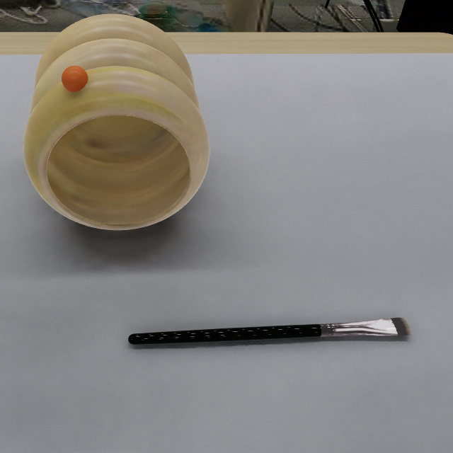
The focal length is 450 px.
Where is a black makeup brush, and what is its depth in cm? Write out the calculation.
Pixel: (365, 327)
Edge pixels: (128, 336), (408, 326)
Span in the image = √((408 − 128)² + (336 − 326)²) = 280 px
Physical span ≈ 14.8 cm
Depth = focal length × physical span / span in the image = 450 × 14.8 / 280 = 23.8 cm
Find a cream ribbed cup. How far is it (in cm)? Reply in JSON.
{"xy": [118, 154], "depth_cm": 33.8}
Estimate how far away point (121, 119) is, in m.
0.329
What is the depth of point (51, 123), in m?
0.219
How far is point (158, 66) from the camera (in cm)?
24.2
